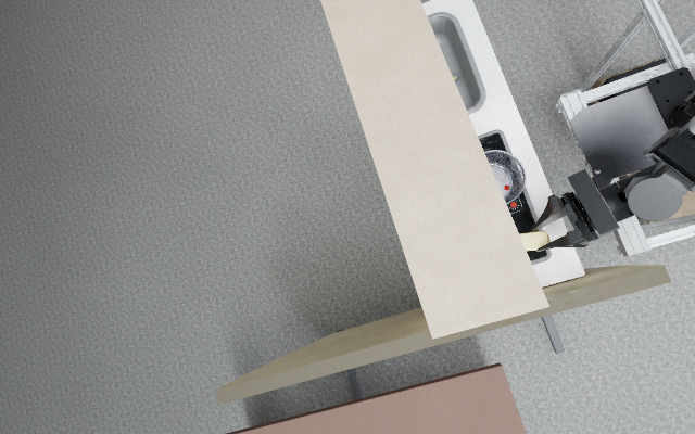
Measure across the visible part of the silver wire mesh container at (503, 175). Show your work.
True size ≈ 9.4 cm
Opposite edges: (499, 149), (518, 195)
Size in pixels = sqrt((518 - 499)^2 + (195 - 149)^2) = 50 px
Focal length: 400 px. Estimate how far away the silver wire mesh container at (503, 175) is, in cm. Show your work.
Distance from the camera = focal length * true size / size in pixels = 400 * 9.4 / 50 = 75.2 cm
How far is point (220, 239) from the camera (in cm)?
169.6
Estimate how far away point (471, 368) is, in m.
1.420
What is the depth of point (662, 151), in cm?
56.8
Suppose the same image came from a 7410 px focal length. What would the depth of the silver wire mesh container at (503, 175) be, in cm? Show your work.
Distance from the camera = focal length * true size / size in pixels = 7410 * 9.4 / 50 = 1393.1 cm
